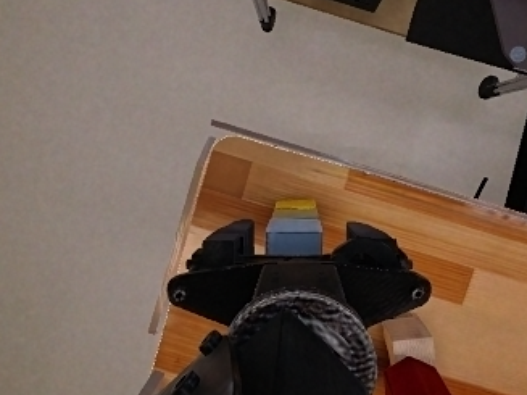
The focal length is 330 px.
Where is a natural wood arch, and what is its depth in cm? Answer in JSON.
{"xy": [398, 332], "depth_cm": 24.4}
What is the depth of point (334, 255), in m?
0.135
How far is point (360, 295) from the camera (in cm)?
12.9
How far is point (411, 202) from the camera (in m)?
0.259
